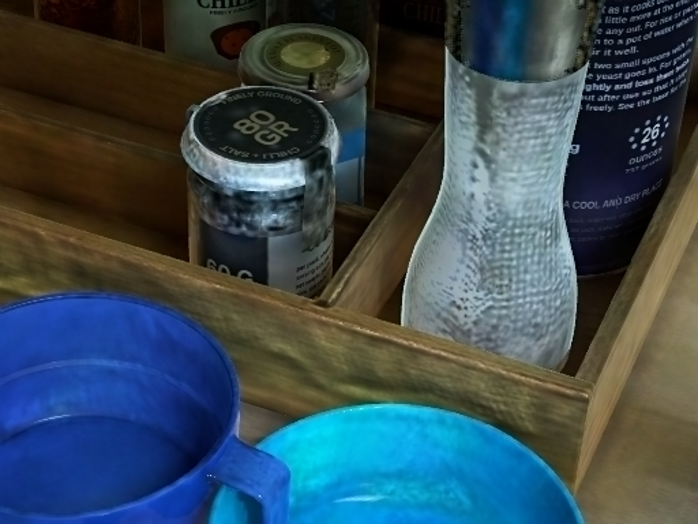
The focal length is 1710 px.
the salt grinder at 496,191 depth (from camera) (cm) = 57.6
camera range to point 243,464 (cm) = 53.8
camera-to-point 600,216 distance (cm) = 65.6
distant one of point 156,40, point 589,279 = point 156,40
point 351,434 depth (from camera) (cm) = 56.8
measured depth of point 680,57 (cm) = 62.8
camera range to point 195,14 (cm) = 72.2
